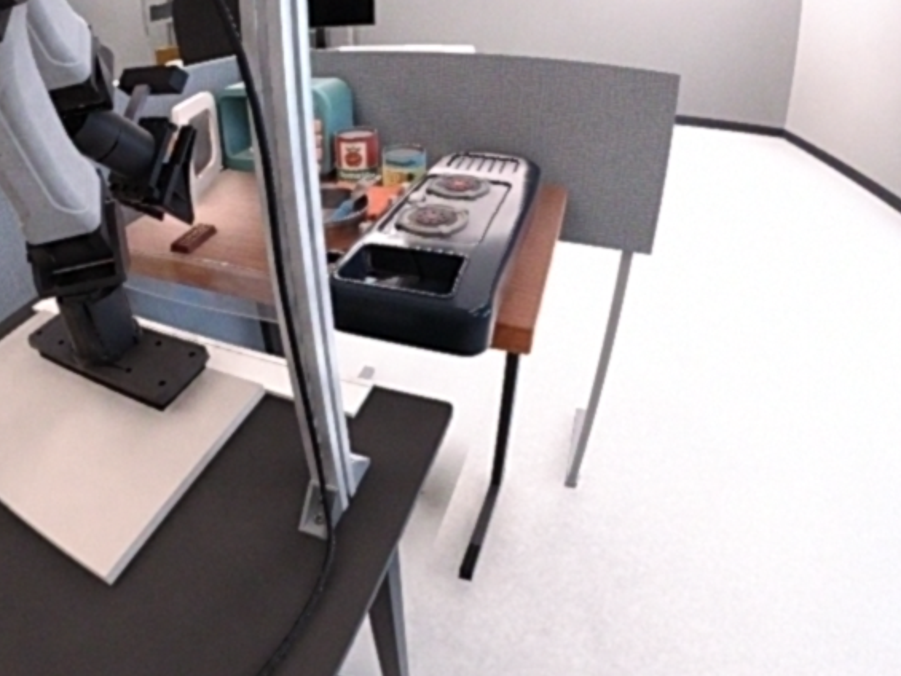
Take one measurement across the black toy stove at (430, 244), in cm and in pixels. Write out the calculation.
True size ≈ 18.1 cm
Endpoints: (359, 229), (516, 263)
Size in the image = √((516 − 359)² + (263 − 229)²) = 161 px
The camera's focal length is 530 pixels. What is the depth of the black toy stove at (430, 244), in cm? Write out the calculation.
Depth = focal length × true size ÷ size in the image = 530 × 18.1 ÷ 161 = 59.6 cm
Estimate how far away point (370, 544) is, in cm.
29.7
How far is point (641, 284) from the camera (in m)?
1.935
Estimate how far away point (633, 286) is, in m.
1.926
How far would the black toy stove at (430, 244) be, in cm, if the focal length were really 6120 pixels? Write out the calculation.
Depth = focal length × true size ÷ size in the image = 6120 × 18.1 ÷ 161 = 688.0 cm
